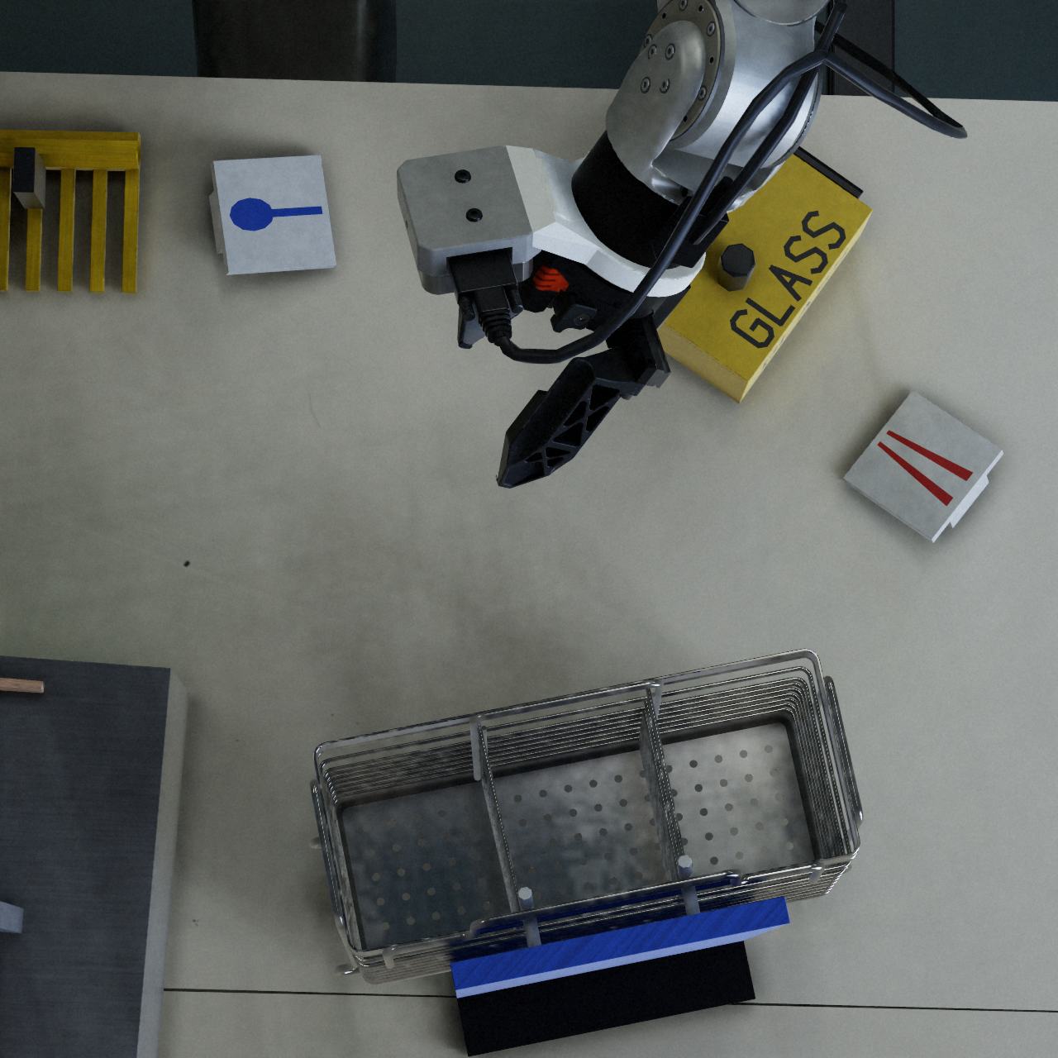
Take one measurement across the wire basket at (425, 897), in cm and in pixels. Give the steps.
Real size ≈ 21.5 cm
Edges: (325, 868), (852, 765)
Size in pixels = √((852 − 325)² + (868 − 765)²) = 537 px
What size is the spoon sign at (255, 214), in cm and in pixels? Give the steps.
Real size ≈ 5.1 cm
Edges: (212, 218), (328, 210)
Size in pixels = √((328 − 212)² + (218 − 210)²) = 116 px
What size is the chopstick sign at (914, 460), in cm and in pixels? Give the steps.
Real size ≈ 5.1 cm
Edges: (877, 434), (974, 501)
Size in pixels = √((974 − 877)² + (501 − 434)²) = 118 px
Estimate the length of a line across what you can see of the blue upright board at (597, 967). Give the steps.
Real size ≈ 12.3 cm
Edges: (456, 996), (752, 937)
Size in pixels = √((752 − 456)² + (996 − 937)²) = 302 px
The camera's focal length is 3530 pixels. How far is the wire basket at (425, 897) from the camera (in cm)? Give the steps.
Depth = focal length × real size ÷ size in pixels = 3530 × 21.5 ÷ 537 = 141.3 cm
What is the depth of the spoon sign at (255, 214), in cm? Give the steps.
Depth = focal length × real size ÷ size in pixels = 3530 × 5.1 ÷ 116 = 155.2 cm
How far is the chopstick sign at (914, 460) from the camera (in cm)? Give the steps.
Depth = focal length × real size ÷ size in pixels = 3530 × 5.1 ÷ 118 = 152.6 cm
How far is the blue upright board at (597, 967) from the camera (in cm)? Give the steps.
Depth = focal length × real size ÷ size in pixels = 3530 × 12.3 ÷ 302 = 143.8 cm
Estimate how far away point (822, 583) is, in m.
1.53
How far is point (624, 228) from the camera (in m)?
1.29
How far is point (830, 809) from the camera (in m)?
1.41
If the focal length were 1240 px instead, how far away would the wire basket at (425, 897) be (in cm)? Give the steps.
Depth = focal length × real size ÷ size in pixels = 1240 × 21.5 ÷ 537 = 49.6 cm
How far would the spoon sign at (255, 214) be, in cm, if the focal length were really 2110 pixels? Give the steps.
Depth = focal length × real size ÷ size in pixels = 2110 × 5.1 ÷ 116 = 92.8 cm
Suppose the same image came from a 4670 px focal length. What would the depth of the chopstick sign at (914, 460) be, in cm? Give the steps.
Depth = focal length × real size ÷ size in pixels = 4670 × 5.1 ÷ 118 = 201.8 cm
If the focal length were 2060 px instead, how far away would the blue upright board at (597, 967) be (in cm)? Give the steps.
Depth = focal length × real size ÷ size in pixels = 2060 × 12.3 ÷ 302 = 83.9 cm
